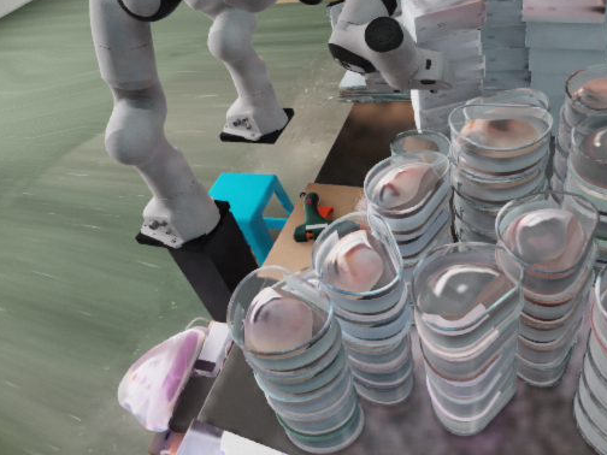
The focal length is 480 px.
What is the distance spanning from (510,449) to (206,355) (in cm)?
82.6

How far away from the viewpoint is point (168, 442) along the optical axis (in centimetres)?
124.9

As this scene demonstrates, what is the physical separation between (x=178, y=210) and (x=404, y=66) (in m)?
0.661

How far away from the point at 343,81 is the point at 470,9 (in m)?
0.604

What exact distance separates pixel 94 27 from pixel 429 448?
0.967 m

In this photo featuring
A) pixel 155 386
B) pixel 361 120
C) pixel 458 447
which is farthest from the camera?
pixel 361 120

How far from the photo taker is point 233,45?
1.285 meters

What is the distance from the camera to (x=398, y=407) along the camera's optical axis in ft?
2.856

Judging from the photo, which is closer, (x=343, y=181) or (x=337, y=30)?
(x=337, y=30)

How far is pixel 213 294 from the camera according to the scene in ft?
4.796

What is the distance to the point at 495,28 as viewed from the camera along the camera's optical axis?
120.6 cm

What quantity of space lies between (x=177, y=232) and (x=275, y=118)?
1.670 ft

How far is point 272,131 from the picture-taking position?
5.095ft

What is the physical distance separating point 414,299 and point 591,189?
392mm

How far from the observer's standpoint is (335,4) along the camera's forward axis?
1.270 m

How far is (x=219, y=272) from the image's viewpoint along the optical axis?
135.3 centimetres

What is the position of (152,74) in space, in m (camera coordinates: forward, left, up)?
(1.012, 0.315, 0.324)

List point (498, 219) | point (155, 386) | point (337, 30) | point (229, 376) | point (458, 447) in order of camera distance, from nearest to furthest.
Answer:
1. point (498, 219)
2. point (458, 447)
3. point (337, 30)
4. point (229, 376)
5. point (155, 386)

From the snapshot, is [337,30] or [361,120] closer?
[337,30]

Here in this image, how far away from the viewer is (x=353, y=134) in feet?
4.830

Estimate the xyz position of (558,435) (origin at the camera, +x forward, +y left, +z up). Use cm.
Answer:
(77.0, -40.6, -32.9)

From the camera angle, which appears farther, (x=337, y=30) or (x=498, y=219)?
(x=337, y=30)

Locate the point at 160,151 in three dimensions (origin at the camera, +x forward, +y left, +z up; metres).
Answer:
(1.087, 0.315, 0.173)
